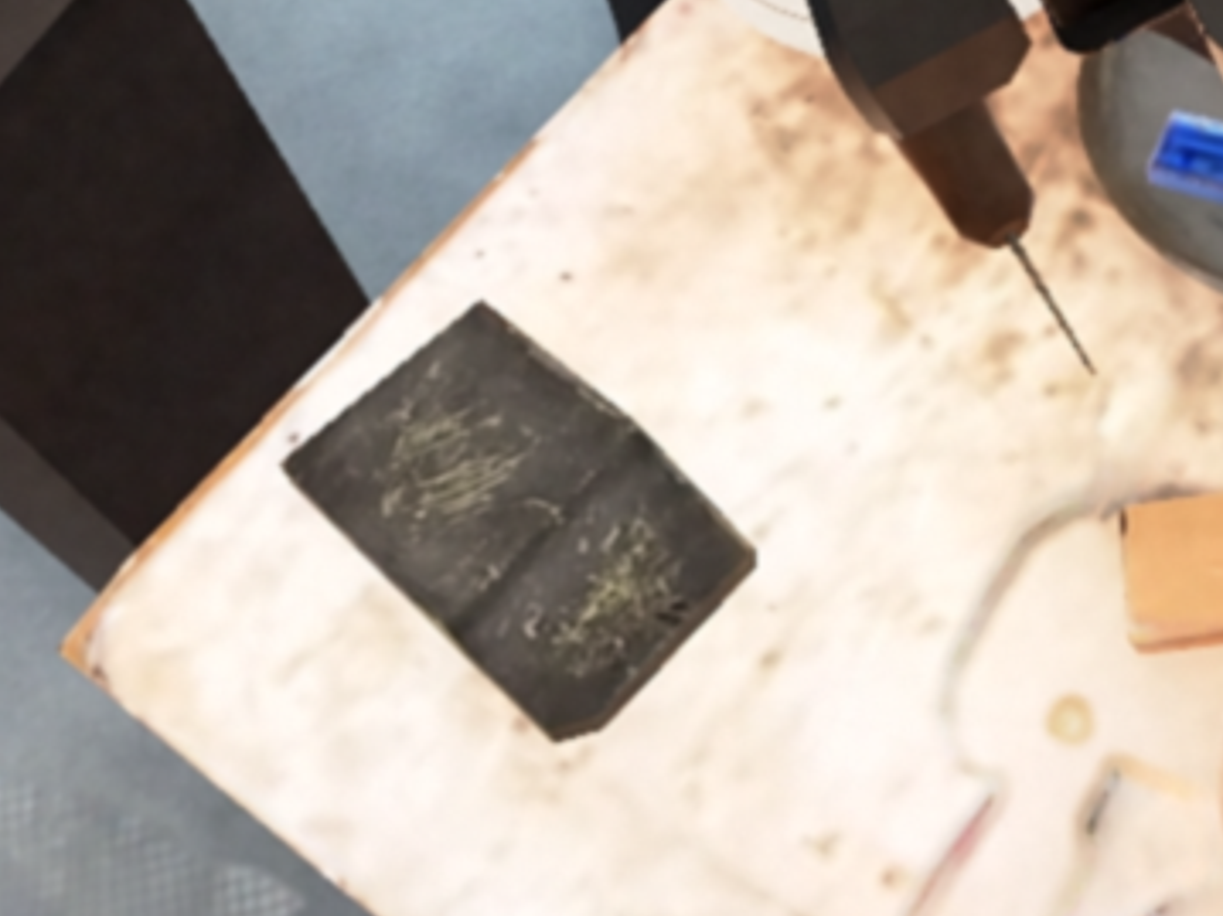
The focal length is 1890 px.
[request] Quick check: the dark grey sharpening stone wider than 16 cm? (Y/N)
[reply] N
